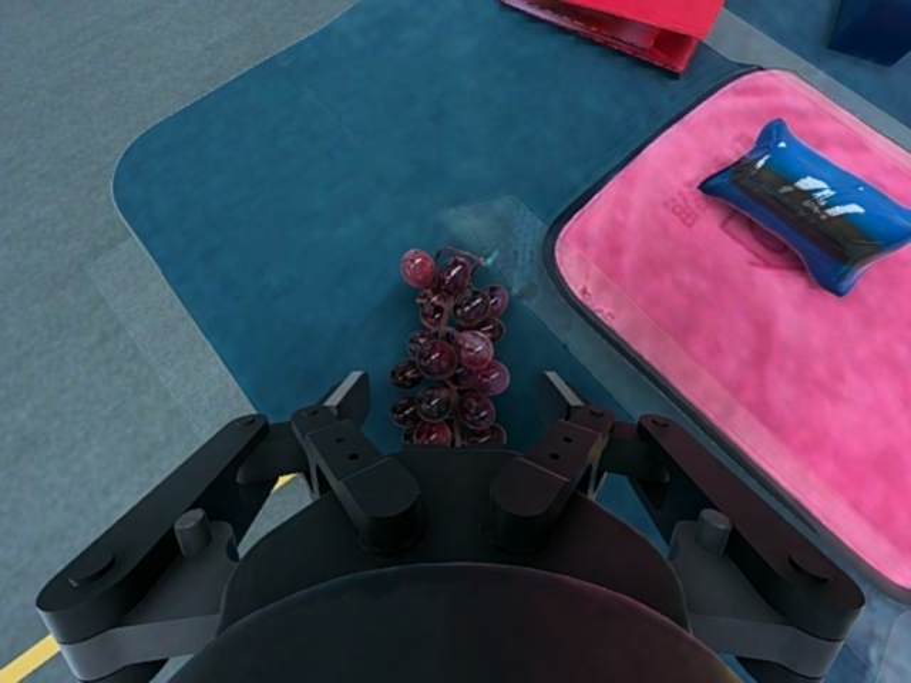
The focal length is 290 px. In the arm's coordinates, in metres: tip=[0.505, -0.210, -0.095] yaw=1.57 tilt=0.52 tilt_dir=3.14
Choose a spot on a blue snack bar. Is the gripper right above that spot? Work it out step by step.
Blue snack bar: pixel (804, 179)
Where the gripper would land: (454, 385)
Gap right in the image ≈ 0.210 m
Gap up in the image ≈ 0.121 m
Image right, in the arm's axes = (cos(yaw), sin(yaw)) = (cos(1.57), sin(1.57)) = (0.001, 1.000)
Image up, in the arm's axes = (-sin(yaw), cos(yaw)) = (-1.000, 0.001)
Move = gap right × image right + gap up × image up = 0.210 × (0.001, 1.000) + 0.121 × (-1.000, 0.001) = (-0.121, 0.210) m
New position = tip + move = (0.505, -0.210) + (-0.121, 0.210) = (0.384, 0.000) m
Distance to move = √((-0.121)² + 0.210²) = 0.242 m
Lined up (within 0.02 m)? 0.242 ≥ 0.02, so no
